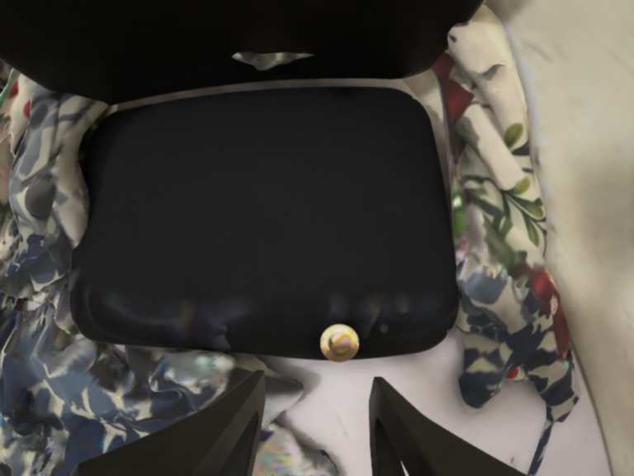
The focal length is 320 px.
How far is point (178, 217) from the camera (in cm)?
16.4
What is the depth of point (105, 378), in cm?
13.9
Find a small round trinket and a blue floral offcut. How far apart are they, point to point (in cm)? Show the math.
Small round trinket: at (333, 347), depth: about 14.2 cm
Blue floral offcut: at (495, 315), depth: about 15.1 cm
Gap in the image plane: about 8.9 cm
Depth gap = 15.1 - 14.2 = 0.9 cm
Straight-line distance = sqrt(gap in the image plane^2 + depth gap^2) = sqrt(8.9^2 + 0.9^2) = 8.9 cm
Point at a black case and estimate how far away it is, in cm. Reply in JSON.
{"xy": [178, 188], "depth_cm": 16.8}
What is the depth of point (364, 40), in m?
0.131
